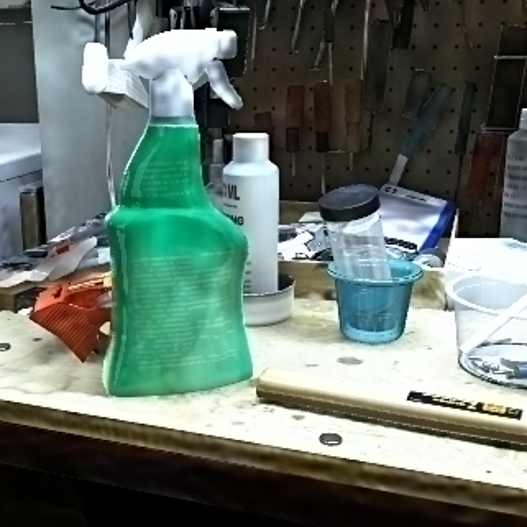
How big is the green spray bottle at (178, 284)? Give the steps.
Real size ≈ 20.5 cm
Edge pixels: (178, 116), (178, 393)
Size in the image = 393 − 116 = 277 px
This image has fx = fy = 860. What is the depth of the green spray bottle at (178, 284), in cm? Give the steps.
Distance = focal length × real size / size in the image = 860 × 20.5 / 277 = 63.6 cm
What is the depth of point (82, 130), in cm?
129.1
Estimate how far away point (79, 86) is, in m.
1.27
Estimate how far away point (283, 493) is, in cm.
58.3
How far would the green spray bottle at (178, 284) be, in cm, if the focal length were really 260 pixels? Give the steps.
Distance = focal length × real size / size in the image = 260 × 20.5 / 277 = 19.2 cm
